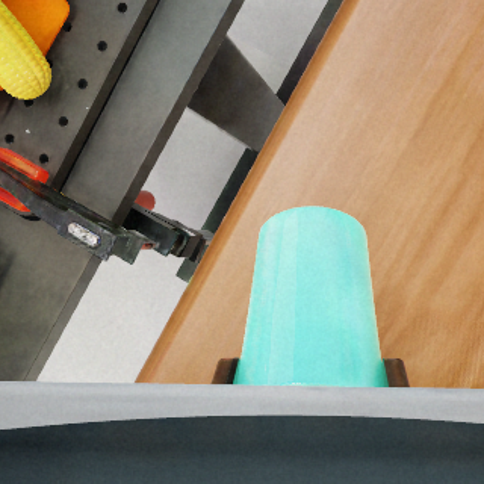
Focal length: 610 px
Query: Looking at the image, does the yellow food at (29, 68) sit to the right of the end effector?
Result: No.
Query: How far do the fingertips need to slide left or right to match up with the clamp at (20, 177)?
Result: 0.174 m left.
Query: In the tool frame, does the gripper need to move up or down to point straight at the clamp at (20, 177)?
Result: Up.
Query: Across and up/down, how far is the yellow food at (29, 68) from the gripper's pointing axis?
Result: 0.160 m left, 0.092 m up.
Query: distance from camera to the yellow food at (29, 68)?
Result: 0.340 m.
